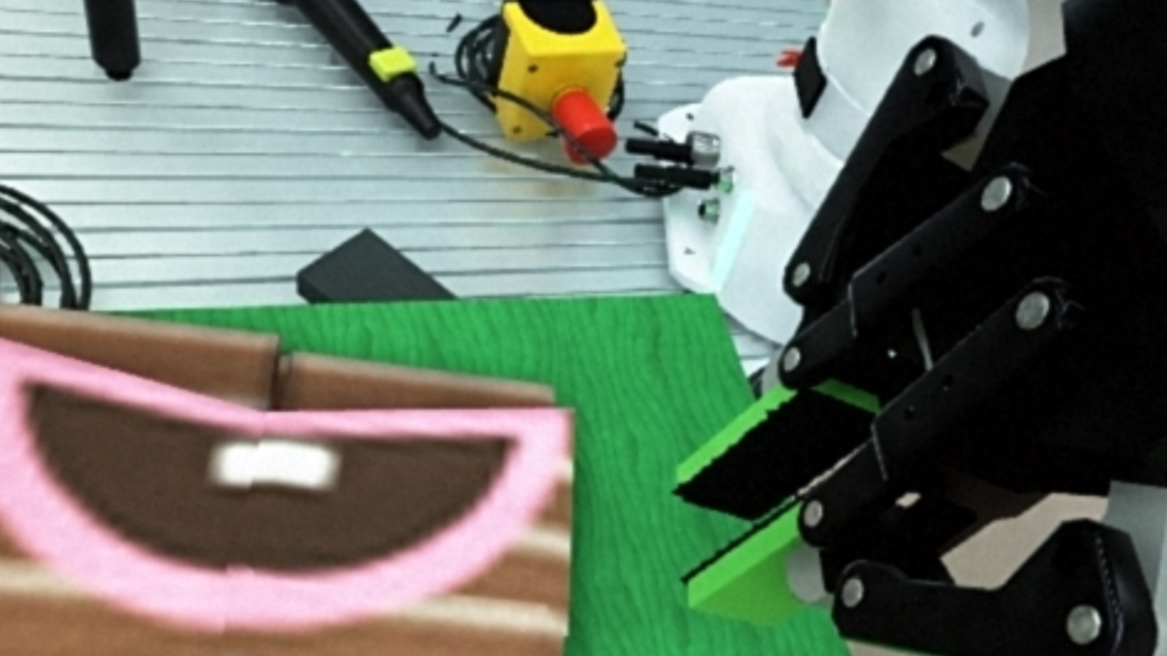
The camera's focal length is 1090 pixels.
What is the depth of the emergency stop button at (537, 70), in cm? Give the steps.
True span ≈ 8.8 cm
Edges: (488, 65), (616, 80)
Apparent span = √((616 − 488)² + (80 − 65)²) = 129 px
Distance from the camera = focal length × true span ÷ apparent span = 1090 × 8.8 ÷ 129 = 74.4 cm
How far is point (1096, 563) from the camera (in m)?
0.15
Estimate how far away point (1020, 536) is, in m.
0.53
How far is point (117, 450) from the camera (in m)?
0.28
